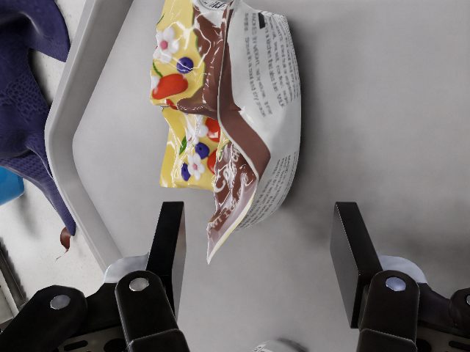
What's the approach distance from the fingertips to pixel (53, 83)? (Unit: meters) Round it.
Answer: 0.27 m
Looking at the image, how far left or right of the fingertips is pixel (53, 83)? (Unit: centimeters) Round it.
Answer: Left by 16 cm
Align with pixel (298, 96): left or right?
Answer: Right
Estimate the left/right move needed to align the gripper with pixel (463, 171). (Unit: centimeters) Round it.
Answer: Right by 7 cm
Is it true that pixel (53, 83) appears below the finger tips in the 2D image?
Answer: No
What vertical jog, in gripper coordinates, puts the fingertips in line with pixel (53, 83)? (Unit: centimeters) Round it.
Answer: Down by 4 cm
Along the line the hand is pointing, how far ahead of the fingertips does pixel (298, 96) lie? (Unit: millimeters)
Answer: 52 mm
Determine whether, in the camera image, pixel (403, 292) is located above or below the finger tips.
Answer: Below
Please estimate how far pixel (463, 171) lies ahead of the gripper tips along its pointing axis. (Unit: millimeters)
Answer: 14 mm
